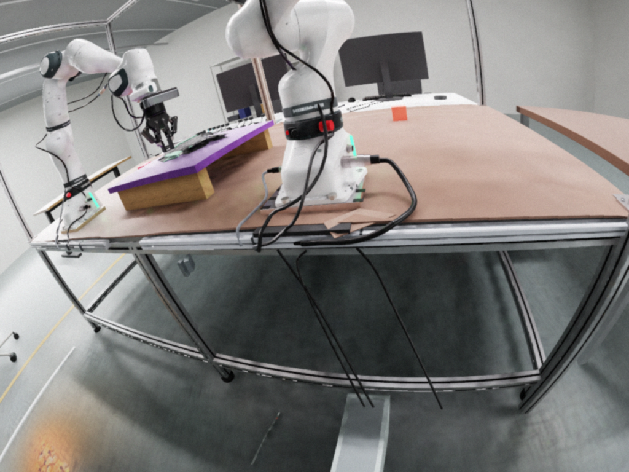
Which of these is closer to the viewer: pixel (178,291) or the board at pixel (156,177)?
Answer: The board at pixel (156,177)
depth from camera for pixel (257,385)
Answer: 995 millimeters
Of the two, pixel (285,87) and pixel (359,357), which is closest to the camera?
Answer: Pixel (285,87)
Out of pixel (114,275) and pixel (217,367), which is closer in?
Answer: Pixel (217,367)
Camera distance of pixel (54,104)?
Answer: 663 millimeters
